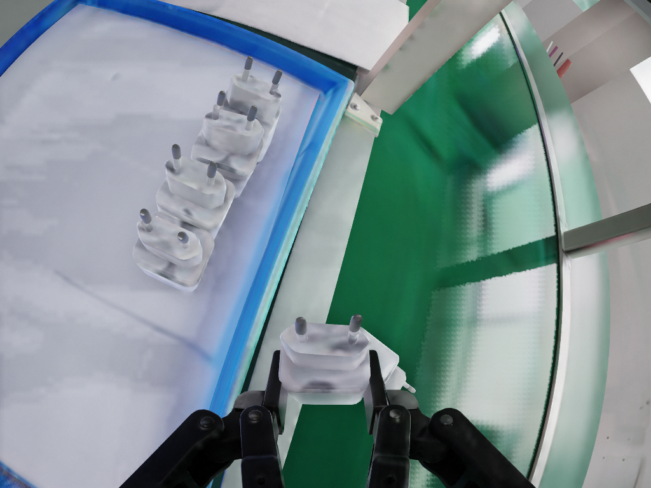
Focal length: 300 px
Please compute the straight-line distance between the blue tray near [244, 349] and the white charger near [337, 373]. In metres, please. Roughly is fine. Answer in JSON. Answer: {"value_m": 0.07}
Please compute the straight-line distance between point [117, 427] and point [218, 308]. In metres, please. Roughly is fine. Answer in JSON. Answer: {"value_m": 0.11}
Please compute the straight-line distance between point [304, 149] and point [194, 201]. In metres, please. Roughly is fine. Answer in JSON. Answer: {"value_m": 0.12}
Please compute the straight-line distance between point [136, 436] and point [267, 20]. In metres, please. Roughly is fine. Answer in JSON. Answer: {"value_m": 0.39}
